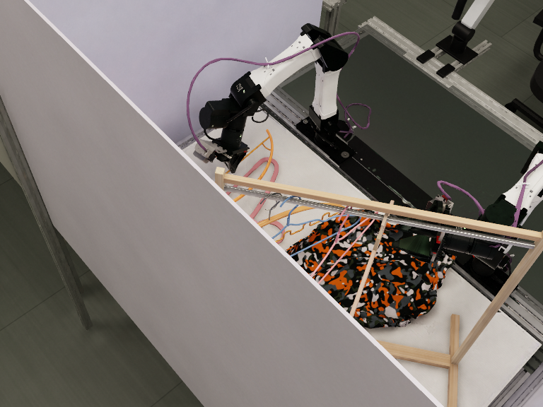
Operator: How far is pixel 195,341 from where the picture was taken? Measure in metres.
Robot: 1.30 meters
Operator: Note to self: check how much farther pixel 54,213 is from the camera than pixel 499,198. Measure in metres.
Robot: 0.39 meters
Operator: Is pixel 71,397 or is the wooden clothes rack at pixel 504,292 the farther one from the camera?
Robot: pixel 71,397
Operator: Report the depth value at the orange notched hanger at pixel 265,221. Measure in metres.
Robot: 1.27 meters
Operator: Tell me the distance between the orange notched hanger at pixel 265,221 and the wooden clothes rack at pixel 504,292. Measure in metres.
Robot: 0.50 meters
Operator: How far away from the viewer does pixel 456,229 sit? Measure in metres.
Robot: 1.18 meters
